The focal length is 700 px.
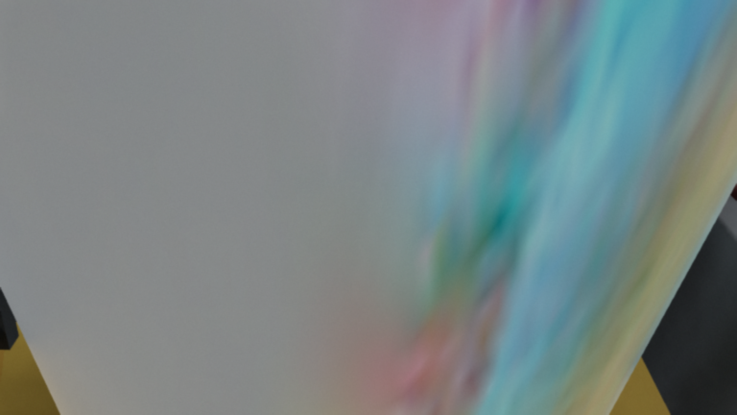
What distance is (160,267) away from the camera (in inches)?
1.27

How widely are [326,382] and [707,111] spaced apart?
0.073 feet

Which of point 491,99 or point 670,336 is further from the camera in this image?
point 670,336

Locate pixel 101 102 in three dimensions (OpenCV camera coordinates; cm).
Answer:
(-1.0, -0.4, 2.6)

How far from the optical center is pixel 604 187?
30 mm

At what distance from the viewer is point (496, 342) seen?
0.118 ft

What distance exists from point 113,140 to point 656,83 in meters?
0.021

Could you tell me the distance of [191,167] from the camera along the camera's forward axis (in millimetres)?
27

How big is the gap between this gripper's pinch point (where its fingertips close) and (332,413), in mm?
41

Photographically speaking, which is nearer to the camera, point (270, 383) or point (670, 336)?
point (270, 383)

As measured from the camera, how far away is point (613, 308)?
0.128 feet

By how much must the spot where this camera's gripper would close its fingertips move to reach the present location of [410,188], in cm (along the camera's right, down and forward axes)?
(0.4, 0.3, -5.0)

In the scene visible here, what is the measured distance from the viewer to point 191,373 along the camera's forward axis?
0.038 m

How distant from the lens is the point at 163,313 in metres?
0.035

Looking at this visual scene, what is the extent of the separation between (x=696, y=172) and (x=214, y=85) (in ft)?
0.075

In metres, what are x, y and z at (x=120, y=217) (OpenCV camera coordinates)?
(-0.011, 0.000, 0.031)

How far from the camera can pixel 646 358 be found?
0.067 meters

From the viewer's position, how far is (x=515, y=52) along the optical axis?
0.94 inches

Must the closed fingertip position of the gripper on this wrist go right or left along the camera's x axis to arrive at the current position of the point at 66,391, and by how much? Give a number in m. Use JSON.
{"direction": "left", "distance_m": 0.018}

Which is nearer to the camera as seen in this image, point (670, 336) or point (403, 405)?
point (403, 405)

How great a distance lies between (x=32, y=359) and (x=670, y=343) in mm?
115

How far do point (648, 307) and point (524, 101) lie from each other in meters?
0.023

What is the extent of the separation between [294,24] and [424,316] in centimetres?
1.6

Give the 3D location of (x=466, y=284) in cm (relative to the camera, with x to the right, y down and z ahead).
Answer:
(0.4, 0.4, 3.2)
